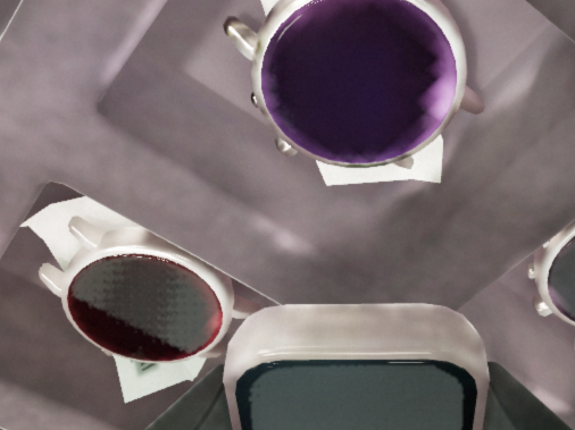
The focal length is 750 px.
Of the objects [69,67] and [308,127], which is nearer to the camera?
[69,67]

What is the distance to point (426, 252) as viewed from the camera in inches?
5.49

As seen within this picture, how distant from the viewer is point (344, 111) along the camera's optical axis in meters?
0.140

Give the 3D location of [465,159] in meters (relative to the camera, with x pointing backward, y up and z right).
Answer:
(-0.141, 0.011, 0.034)

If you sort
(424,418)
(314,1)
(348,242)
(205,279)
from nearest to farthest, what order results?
(424,418) → (314,1) → (348,242) → (205,279)

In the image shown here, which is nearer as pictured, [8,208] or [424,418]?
[424,418]

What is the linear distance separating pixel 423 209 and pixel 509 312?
0.156 feet

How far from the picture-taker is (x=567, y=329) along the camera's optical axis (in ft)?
0.624

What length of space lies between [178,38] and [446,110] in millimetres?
54

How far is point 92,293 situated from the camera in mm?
175

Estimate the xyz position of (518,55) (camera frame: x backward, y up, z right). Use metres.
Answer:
(-0.144, 0.032, 0.045)

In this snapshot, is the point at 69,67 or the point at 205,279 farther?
the point at 205,279

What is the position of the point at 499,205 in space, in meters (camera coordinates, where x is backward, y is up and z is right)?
(-0.131, 0.002, 0.038)

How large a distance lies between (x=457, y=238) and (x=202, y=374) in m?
0.091

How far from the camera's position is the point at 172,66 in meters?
0.151

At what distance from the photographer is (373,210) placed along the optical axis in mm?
163

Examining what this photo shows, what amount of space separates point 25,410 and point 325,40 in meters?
0.111

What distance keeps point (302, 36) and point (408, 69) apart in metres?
0.020

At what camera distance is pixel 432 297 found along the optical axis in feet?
0.481

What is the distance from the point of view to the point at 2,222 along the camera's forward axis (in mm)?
143

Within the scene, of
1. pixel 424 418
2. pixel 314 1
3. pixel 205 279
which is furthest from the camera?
pixel 205 279

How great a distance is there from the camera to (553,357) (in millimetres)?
176

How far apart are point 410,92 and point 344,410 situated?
0.200 ft
